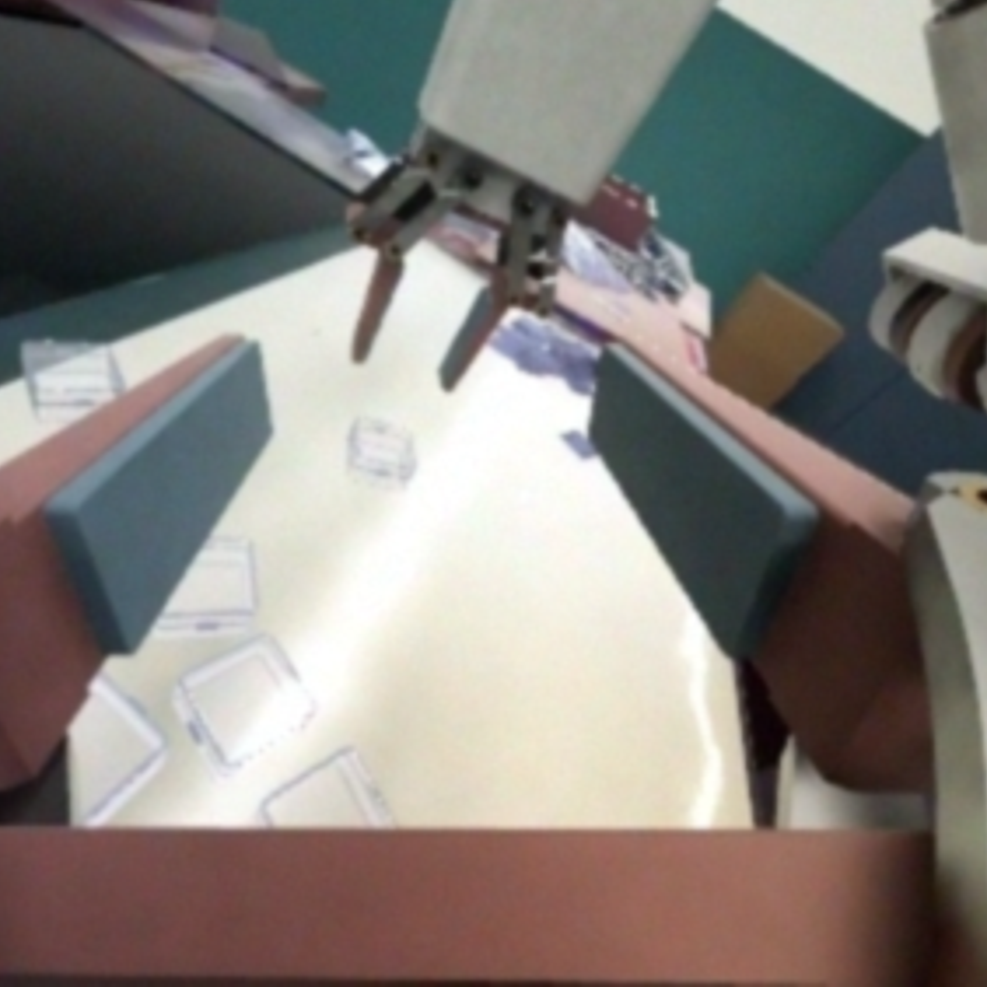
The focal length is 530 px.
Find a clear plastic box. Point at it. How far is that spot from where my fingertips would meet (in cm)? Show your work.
Where the fingertips would meet: at (430, 376), depth ≈ 11.0 cm
Clear plastic box: at (386, 442), depth ≈ 31.6 cm
Ahead = object depth − fingertip depth = 31.6 − 11.0 = 20.6 cm
Right of the fingertips ≈ -2.6 cm
Down from the fingertips ≈ -0.3 cm
Total distance = √(ahead² + right² + down²) = √(20.6² + (-2.6)² + (-0.3)²) = 20.8 cm
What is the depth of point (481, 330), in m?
0.287
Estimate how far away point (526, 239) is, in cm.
24.9
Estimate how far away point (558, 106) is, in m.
0.207
